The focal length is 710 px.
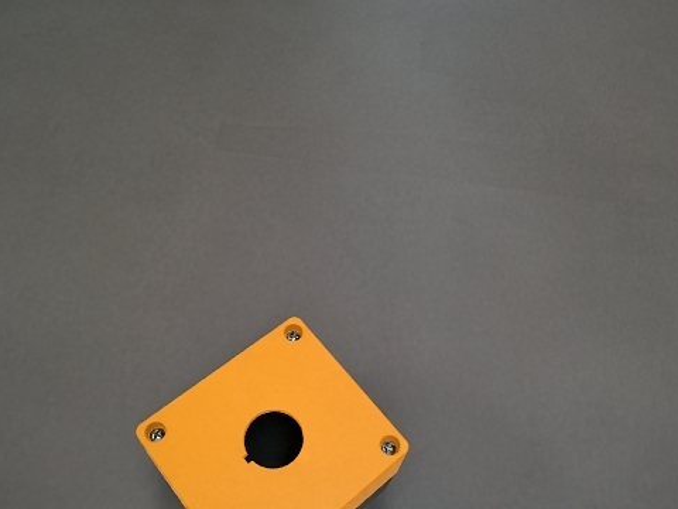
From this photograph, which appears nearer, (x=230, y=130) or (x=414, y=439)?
(x=414, y=439)

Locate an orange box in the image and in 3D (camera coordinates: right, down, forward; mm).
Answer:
(246, 426), at (-35, 66, 272)

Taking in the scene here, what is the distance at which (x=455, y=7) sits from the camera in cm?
49.9

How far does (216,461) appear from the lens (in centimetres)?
26.4

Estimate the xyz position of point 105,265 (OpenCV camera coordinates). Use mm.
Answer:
(-123, 6, 378)

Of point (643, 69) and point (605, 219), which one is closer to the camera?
point (605, 219)

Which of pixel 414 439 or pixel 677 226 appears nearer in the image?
pixel 414 439

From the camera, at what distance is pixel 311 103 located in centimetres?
44.5

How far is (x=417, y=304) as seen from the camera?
377 mm

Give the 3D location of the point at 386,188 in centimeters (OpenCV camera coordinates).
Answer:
(2.8, -3.8, 41.5)

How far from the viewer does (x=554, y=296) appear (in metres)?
0.38

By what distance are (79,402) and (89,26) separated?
256mm

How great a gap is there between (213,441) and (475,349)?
0.505 ft

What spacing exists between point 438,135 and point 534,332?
0.456 ft

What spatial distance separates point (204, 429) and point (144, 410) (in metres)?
0.08

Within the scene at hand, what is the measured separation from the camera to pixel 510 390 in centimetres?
35.5

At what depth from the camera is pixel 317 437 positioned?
0.890 feet

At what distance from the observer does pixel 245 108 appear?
43.9cm
